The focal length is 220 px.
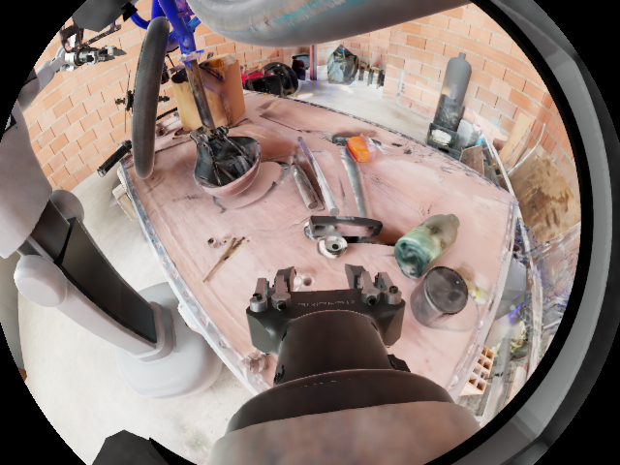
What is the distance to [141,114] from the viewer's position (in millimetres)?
261

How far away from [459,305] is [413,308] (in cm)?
6.2

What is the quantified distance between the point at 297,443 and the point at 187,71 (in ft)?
1.43

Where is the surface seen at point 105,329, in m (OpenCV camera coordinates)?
(-0.604, 0.287, 0.410)

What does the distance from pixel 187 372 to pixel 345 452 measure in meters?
0.96

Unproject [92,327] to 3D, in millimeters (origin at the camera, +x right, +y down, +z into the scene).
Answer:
(-629, 276, 377)

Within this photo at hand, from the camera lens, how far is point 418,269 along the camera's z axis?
26.4cm

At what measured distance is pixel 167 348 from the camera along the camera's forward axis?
66.5cm

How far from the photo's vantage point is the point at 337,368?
5.5 cm

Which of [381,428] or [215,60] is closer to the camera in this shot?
[381,428]

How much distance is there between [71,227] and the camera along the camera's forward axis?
30.9cm

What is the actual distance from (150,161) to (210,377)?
854 mm

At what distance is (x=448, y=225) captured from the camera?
0.28m

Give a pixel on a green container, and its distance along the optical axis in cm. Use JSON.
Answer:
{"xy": [436, 239], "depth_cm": 26.3}

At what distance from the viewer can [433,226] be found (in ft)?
0.91

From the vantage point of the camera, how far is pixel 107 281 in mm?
442

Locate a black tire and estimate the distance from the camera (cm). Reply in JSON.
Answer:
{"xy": [139, 133], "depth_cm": 28.1}

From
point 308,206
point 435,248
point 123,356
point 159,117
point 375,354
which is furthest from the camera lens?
point 123,356

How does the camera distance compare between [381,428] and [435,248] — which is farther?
[435,248]

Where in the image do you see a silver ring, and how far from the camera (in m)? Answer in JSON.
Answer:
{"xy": [329, 248], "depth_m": 0.318}
